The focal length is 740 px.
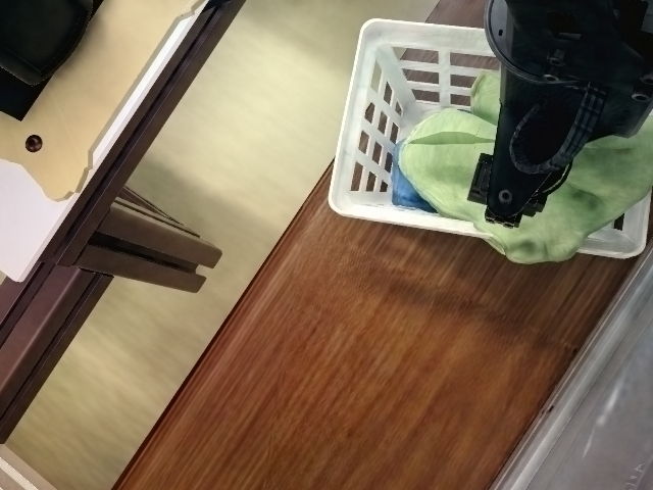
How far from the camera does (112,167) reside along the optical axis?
0.399 m

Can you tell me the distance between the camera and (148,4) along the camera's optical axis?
0.357 meters

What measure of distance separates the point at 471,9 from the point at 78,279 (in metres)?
0.272

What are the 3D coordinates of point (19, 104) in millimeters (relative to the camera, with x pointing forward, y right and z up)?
(356, -147, 67)

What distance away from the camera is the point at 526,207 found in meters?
0.267

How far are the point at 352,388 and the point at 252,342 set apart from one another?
63 millimetres

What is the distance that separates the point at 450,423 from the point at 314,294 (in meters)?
0.102

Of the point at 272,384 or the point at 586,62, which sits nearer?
the point at 586,62

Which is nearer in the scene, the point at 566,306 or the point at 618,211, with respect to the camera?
the point at 618,211

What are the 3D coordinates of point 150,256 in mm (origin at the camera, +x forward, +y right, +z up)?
(503, -119, -8)

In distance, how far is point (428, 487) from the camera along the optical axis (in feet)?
1.293

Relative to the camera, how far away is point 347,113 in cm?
36.8

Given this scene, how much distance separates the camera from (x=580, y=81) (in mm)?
209

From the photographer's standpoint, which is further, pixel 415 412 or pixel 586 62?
pixel 415 412

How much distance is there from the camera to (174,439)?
428 millimetres

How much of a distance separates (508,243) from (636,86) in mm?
155

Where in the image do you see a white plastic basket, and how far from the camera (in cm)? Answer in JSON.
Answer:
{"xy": [348, 144], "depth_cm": 37.5}

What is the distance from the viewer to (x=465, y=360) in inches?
15.73
